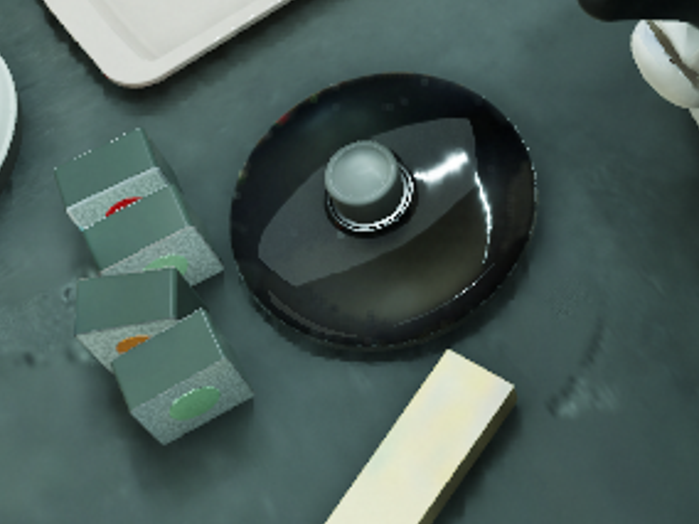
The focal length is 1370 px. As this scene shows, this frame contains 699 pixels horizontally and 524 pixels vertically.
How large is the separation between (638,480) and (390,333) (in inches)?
3.67

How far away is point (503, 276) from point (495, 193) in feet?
0.10

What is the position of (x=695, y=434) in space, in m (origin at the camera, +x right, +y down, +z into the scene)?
(0.108, 0.053, 0.444)

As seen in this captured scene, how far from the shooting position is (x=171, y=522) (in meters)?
0.47

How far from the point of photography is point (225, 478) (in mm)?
473

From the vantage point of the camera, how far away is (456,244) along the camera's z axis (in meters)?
0.48

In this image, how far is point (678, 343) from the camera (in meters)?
0.46

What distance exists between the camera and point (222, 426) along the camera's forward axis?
48.2cm

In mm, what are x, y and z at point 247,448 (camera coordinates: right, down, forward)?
(-35, 63, 476)

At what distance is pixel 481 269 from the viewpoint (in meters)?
0.47

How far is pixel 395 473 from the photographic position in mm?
447

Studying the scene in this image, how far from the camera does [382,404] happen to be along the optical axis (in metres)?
0.47

